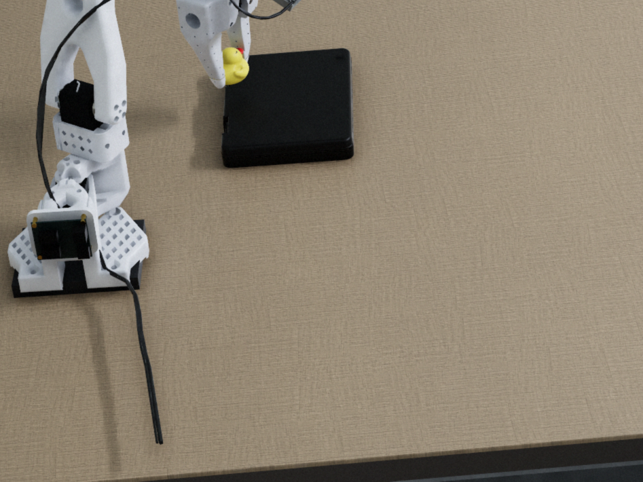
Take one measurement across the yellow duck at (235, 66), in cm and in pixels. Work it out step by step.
Actual size ≈ 3.0 cm
Endpoints: (235, 48), (236, 83)
Apparent size = sqrt((236 - 235)^2 + (83 - 48)^2) = 35 px
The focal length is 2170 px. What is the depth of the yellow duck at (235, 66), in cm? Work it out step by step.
Depth = focal length * actual size / apparent size = 2170 * 3.0 / 35 = 186.0 cm
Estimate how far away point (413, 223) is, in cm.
172.4
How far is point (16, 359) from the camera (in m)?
1.64
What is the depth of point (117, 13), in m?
2.06
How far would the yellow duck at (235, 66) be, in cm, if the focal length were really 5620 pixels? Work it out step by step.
Depth = focal length * actual size / apparent size = 5620 * 3.0 / 35 = 481.7 cm
